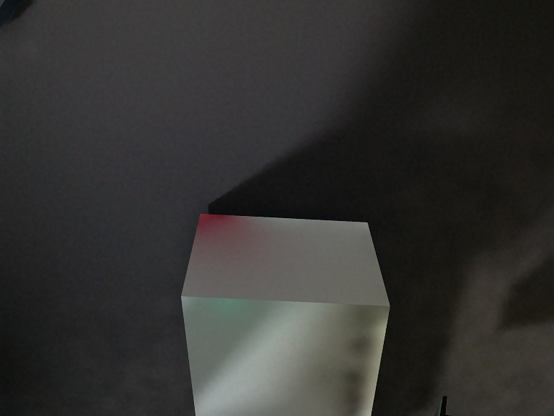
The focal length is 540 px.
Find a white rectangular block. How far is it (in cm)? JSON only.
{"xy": [293, 354], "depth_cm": 8.4}
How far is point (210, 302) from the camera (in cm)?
7.9
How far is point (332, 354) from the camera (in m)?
0.084
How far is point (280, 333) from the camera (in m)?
0.082
